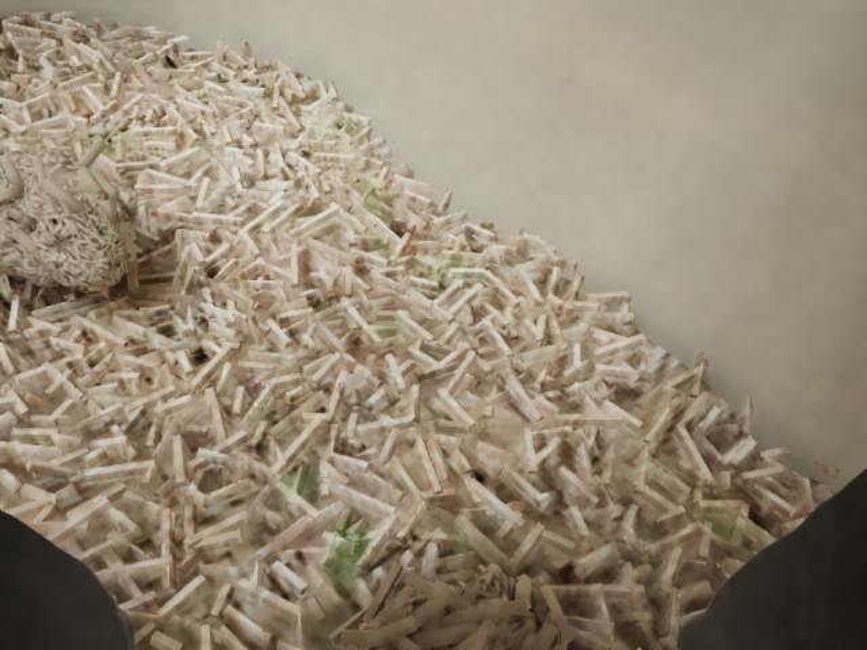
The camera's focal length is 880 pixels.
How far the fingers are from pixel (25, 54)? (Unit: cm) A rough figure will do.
13

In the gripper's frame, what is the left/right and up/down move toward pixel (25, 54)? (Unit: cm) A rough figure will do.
left 7 / up 5

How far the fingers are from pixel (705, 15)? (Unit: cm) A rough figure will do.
7

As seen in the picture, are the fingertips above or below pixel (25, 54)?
below

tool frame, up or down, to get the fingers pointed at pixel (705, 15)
up

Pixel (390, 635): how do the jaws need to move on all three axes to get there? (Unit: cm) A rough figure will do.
left 0 / down 1 / forward 1

